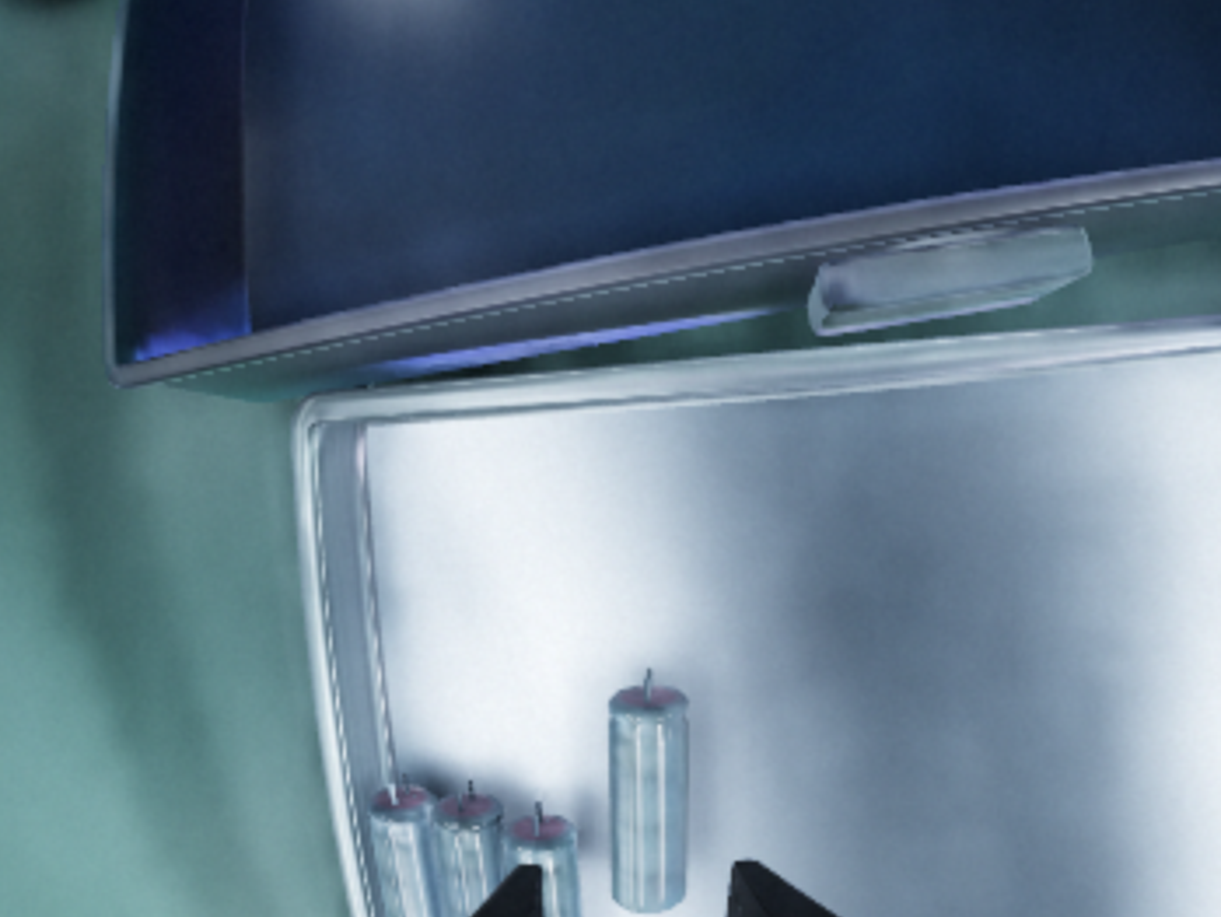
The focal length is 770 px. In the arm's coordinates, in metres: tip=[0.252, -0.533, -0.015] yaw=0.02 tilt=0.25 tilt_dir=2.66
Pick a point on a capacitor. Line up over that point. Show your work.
Capacitor: at (648, 852)
Spot straight below the gripper: (669, 791)
Gap right in the image ≈ -0.002 m
Gap up in the image ≈ -0.012 m
Image right, in the arm's axes = (cos(yaw), sin(yaw)) = (cos(0.02), sin(0.02)) = (1.000, 0.020)
Image up, in the arm's axes = (-sin(yaw), cos(yaw)) = (-0.020, 1.000)
Move = gap right · image right + gap up · image up = -0.002 · (1.000, 0.020) + (-0.012) · (-0.020, 1.000) = (-0.002, -0.012) m
Target = tip + move = (0.252, -0.533) + (-0.002, -0.012) = (0.250, -0.545) m
Distance to move = √((-0.002)² + (-0.012)²) = 0.012 m
Lined up before moving (within 0.02 m)? 0.012 < 0.02, so yes
